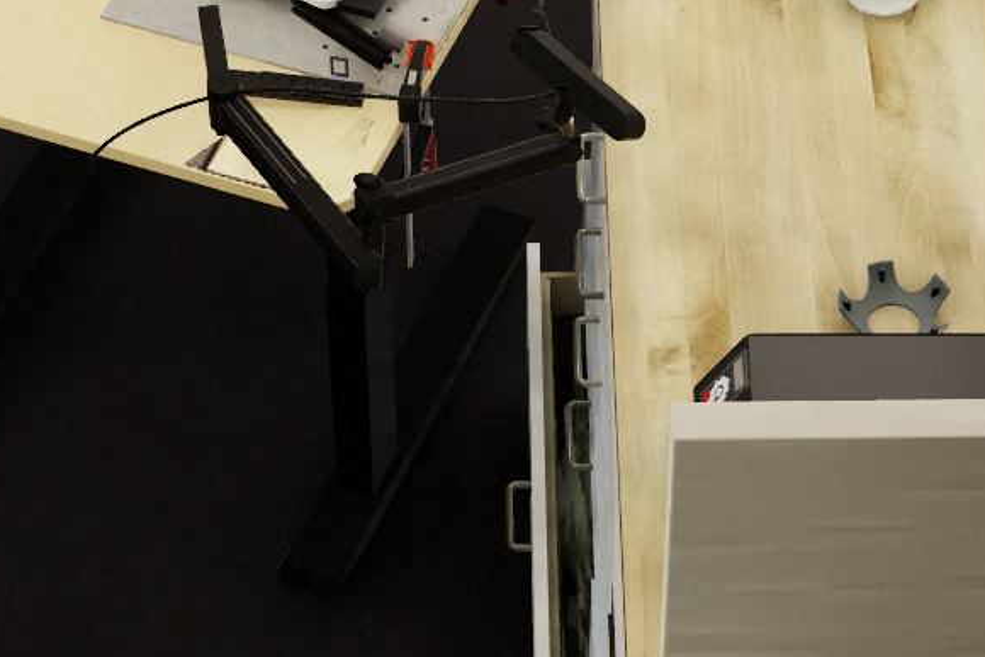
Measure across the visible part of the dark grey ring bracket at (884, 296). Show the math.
Real size ~ 10.9 cm
Edges: (837, 296), (947, 296)
Size in the image = 947 - 837 = 110 px
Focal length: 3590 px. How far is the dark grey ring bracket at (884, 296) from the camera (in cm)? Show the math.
Depth = focal length * real size / size in the image = 3590 * 10.9 / 110 = 355.7 cm
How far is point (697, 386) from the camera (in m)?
3.382
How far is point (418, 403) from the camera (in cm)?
454.5
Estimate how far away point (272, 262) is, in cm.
483.1
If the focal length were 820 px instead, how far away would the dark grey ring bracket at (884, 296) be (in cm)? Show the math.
Depth = focal length * real size / size in the image = 820 * 10.9 / 110 = 81.3 cm
